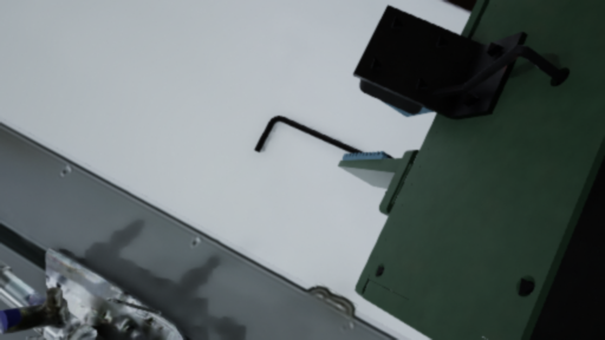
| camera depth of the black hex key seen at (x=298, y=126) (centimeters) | 32.9 |
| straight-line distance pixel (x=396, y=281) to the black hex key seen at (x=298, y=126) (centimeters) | 20.2 |
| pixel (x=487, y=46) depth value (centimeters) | 15.4 |
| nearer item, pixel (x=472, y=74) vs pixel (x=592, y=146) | pixel (x=592, y=146) |
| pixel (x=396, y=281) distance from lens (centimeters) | 13.8 |
